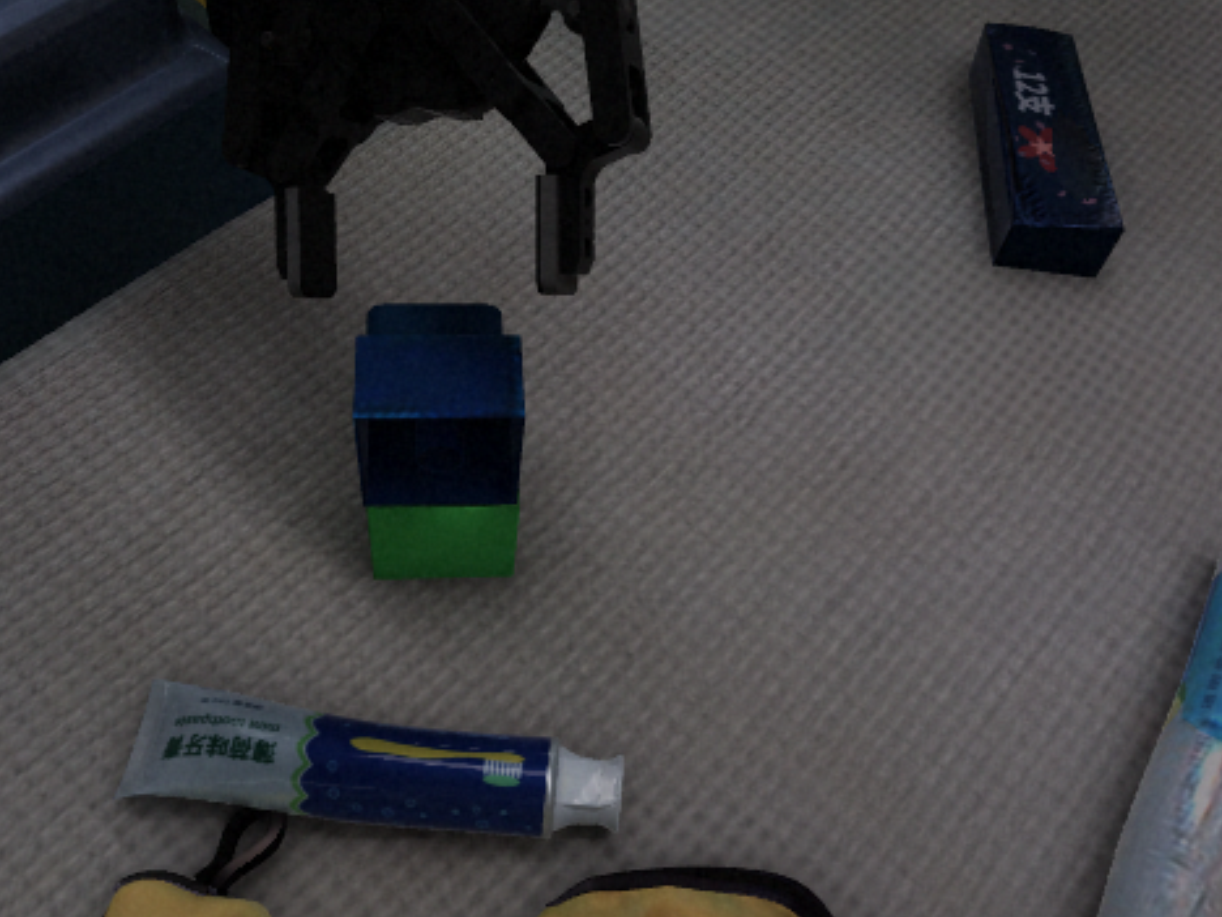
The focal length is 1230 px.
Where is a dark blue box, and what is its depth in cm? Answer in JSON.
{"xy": [1066, 194], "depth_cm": 66.1}
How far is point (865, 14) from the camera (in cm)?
79.5
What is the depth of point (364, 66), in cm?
40.4
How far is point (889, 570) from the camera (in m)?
0.57
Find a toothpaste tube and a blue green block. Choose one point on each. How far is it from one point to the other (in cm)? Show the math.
Toothpaste tube: pixel (197, 761), depth ≈ 47.2 cm
Blue green block: pixel (455, 427), depth ≈ 47.4 cm
Gap in the image plane ≈ 16.2 cm
Depth gap = 47.4 − 47.2 = 0.2 cm
Total distance = √(gap in the image plane² + depth gap²) = √(16.2² + 0.2²) = 16.2 cm
